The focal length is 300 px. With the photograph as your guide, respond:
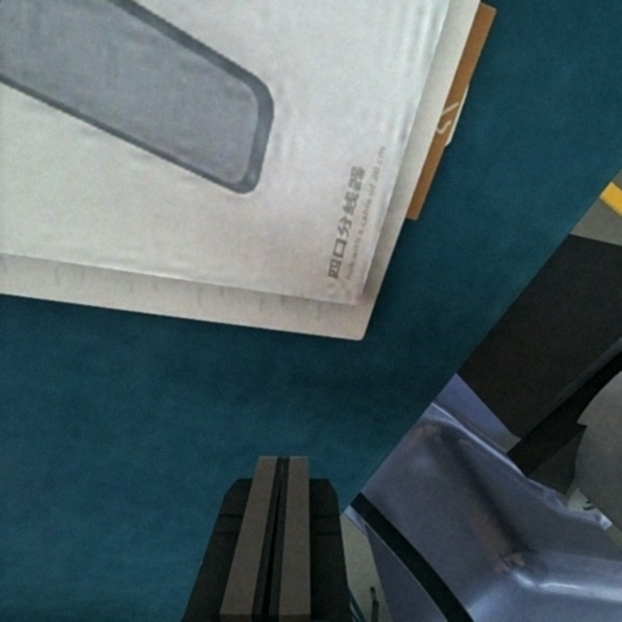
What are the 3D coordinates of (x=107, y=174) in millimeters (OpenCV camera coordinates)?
(-52, -35, 78)

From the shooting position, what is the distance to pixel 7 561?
19.0cm

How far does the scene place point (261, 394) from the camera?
0.528 ft

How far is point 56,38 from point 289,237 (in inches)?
2.59

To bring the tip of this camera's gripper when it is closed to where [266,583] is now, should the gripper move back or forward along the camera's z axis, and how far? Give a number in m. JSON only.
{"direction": "back", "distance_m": 0.026}

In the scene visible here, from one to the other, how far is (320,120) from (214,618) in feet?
0.35

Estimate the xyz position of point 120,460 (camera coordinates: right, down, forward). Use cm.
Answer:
(-10.5, 8.2, 16.7)

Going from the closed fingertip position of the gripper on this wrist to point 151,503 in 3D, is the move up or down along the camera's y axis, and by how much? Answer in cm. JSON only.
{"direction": "down", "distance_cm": 6.7}

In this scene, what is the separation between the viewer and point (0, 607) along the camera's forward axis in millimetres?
210

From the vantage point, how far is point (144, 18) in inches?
2.61

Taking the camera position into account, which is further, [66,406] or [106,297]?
[66,406]

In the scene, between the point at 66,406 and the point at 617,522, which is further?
the point at 617,522

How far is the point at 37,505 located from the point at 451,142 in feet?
0.92

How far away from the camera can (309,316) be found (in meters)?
0.13

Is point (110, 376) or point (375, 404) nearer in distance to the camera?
point (110, 376)

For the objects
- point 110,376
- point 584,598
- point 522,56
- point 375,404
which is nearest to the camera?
point 522,56

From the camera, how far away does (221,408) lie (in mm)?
162

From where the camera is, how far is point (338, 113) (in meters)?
0.08

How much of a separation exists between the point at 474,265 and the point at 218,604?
151 millimetres

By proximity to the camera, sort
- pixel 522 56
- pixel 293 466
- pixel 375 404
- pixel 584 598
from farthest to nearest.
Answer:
pixel 584 598
pixel 375 404
pixel 522 56
pixel 293 466

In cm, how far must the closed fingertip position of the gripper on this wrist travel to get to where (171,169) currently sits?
9.2

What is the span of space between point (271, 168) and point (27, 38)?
56 mm

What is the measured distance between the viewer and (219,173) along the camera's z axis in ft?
0.27

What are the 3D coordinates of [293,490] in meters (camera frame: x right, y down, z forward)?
(-0.004, 0.042, 0.071)

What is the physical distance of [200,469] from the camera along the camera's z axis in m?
0.18

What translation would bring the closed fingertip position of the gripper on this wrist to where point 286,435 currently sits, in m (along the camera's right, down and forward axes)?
(-0.007, 0.022, 0.097)

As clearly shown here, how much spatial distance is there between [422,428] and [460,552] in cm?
13.0
